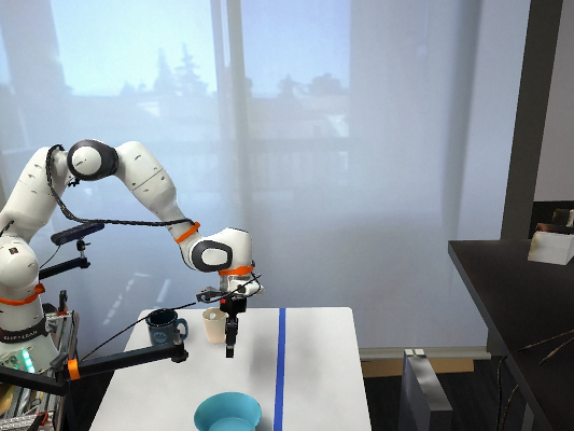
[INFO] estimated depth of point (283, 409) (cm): 160
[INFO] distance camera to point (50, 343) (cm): 160
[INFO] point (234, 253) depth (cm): 158
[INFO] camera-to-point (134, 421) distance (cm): 157
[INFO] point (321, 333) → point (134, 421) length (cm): 66
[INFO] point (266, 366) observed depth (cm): 177
